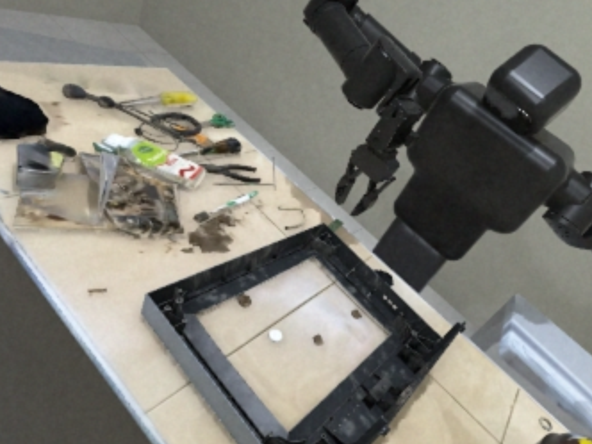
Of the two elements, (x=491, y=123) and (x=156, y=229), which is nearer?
(x=156, y=229)

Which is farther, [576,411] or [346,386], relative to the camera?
[576,411]

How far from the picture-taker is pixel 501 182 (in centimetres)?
86.7

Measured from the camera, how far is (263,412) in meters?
0.58

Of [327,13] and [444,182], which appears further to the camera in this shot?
[444,182]

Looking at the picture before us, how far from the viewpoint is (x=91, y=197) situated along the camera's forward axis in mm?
743

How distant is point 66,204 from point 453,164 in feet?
2.48

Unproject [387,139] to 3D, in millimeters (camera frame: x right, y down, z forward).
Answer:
(168, -150, 745)

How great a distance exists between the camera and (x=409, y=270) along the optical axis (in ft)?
3.70

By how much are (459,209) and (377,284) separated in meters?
0.31

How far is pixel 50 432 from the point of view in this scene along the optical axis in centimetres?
81.8

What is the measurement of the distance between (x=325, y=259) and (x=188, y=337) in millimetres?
332

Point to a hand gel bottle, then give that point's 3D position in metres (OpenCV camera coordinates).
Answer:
[136, 148], at (-0.295, -0.140, 0.835)

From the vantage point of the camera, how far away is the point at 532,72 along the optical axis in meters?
0.75

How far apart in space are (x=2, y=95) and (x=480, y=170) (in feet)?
3.12

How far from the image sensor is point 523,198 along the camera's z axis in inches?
33.40

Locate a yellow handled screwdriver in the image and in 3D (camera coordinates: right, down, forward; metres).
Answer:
[172, 98], at (-0.290, -0.296, 1.041)

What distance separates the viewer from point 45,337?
2.348 ft

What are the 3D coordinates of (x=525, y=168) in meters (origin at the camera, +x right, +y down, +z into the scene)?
(0.482, -0.112, 0.825)
